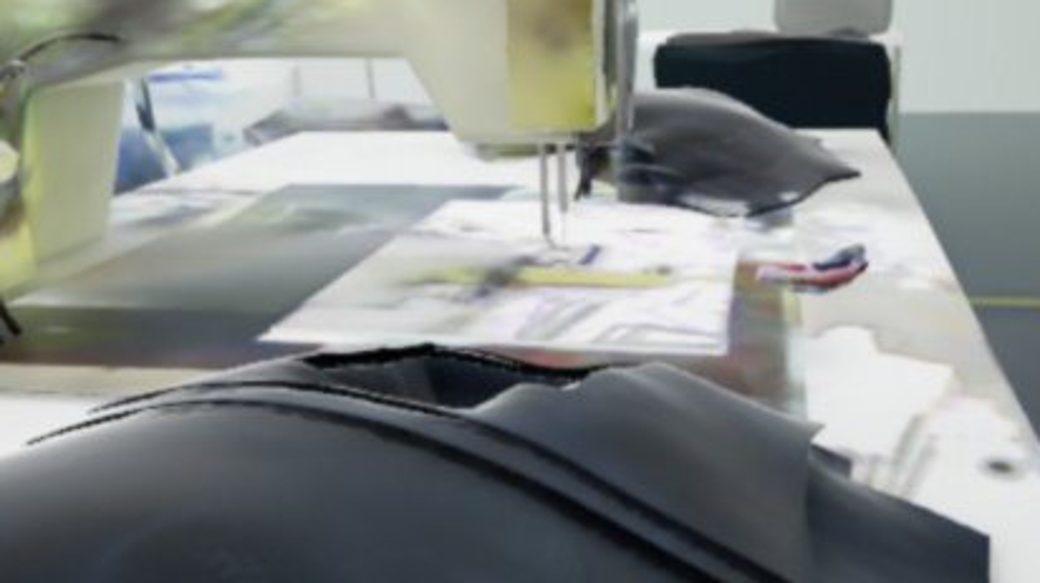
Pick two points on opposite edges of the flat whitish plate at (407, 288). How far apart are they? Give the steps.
True size: about 33.3 cm
Edges: (358, 263), (731, 282)
Size in the image = sqrt((731 - 358)^2 + (282 - 263)^2) = 373 px
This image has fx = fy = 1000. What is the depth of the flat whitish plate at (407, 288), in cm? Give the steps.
Distance from the camera = focal length * true size / size in the image = 1000 * 33.3 / 373 = 89.3 cm
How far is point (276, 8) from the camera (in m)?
0.797
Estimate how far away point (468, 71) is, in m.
0.776
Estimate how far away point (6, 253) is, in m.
0.863
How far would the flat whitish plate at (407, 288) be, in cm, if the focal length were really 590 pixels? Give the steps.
Distance from the camera = focal length * true size / size in the image = 590 * 33.3 / 373 = 52.7 cm
